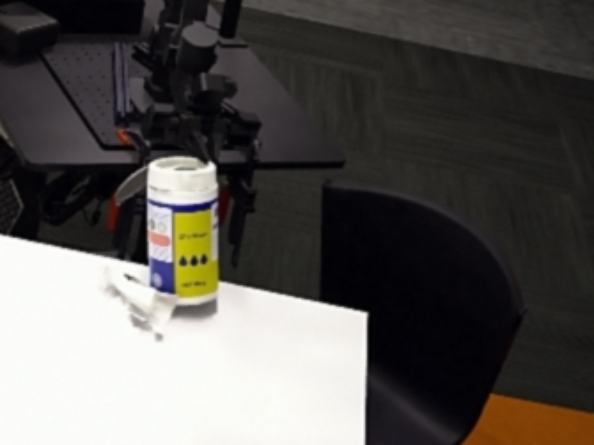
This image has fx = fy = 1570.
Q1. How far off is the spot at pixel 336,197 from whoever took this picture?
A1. The spot at pixel 336,197 sits about 9.4 ft away.

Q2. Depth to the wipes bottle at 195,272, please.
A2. The wipes bottle at 195,272 sits about 8.0 ft away.

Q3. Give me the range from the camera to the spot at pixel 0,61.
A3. The camera is 9.6 ft from the spot at pixel 0,61.

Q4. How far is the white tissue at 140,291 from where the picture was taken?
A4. The white tissue at 140,291 sits about 8.0 ft away.

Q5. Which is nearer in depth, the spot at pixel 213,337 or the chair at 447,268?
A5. The spot at pixel 213,337, it seems.

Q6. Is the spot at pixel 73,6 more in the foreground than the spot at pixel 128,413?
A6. Nope.

